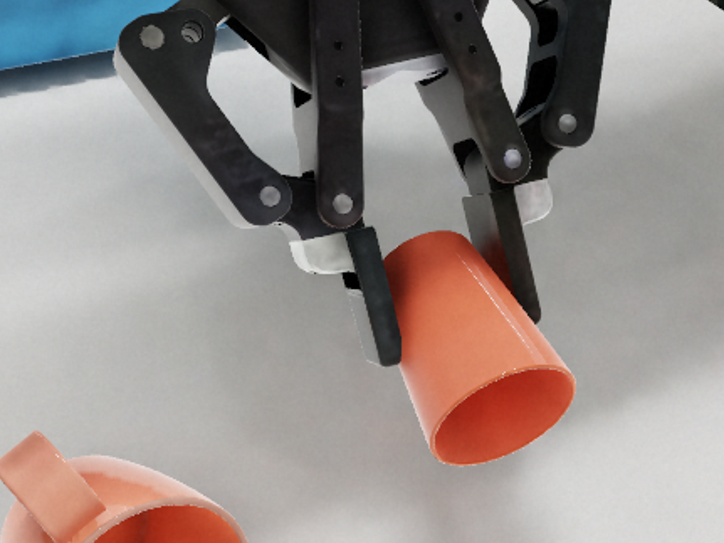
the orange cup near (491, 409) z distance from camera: 12 in
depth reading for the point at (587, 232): 16 in
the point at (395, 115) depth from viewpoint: 19 in
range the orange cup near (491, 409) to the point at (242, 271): 5 in
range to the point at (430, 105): 12 in
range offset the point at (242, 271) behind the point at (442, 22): 5 in
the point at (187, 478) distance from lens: 13 in
